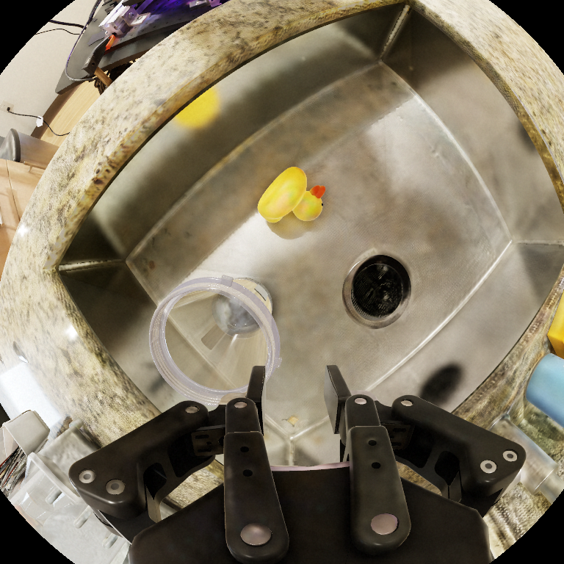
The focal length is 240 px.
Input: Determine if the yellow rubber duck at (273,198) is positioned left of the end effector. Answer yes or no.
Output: yes
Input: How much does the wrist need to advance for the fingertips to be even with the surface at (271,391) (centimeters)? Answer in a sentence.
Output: The along-axis distance from the fingertips to the surface at (271,391) works out to 19.4 centimeters.
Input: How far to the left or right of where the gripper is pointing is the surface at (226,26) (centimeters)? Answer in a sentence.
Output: Measured sideways from the fingers, the position of the surface at (226,26) is 5.7 centimeters left.
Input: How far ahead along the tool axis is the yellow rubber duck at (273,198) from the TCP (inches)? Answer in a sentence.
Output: Counting only the direction the gripper points, the yellow rubber duck at (273,198) is ahead of the jaw tips by 5.0 inches.
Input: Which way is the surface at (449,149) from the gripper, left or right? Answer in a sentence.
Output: Measured against the claw, the surface at (449,149) lies right.
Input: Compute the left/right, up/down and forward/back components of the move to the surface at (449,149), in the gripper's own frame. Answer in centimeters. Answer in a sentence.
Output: The TCP reaches the surface at (449,149) after a tool-frame translation of 25.4 centimeters right, 25.0 centimeters up and 16.6 centimeters forward.
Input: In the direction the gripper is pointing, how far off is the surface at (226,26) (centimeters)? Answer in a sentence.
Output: In the pointing direction, the distance still to close between the jaws and the surface at (226,26) is 1.9 centimeters.
